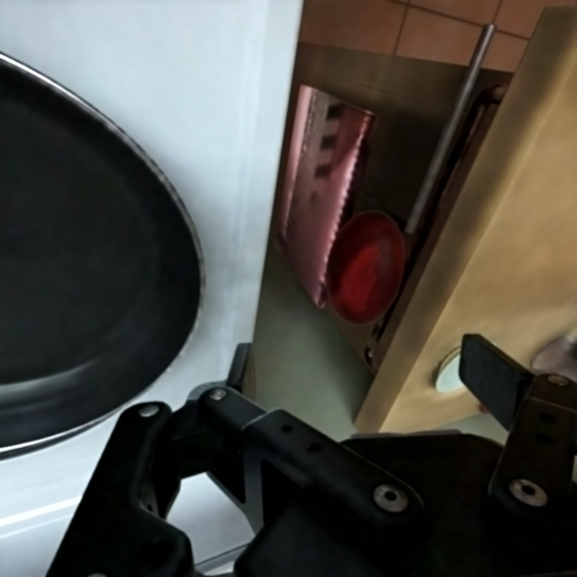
Using the gripper's own axes, the move from the fingertips to the point at (231,535) is 7.6 cm left, 21.9 cm down and 9.1 cm forward.
The planar move that aligns the end effector with the point at (53,352) is 16.9 cm left and 2.5 cm down.
Projected onto the approach axis, the distance from the fingertips to the point at (43,51) comes to 1.8 cm.
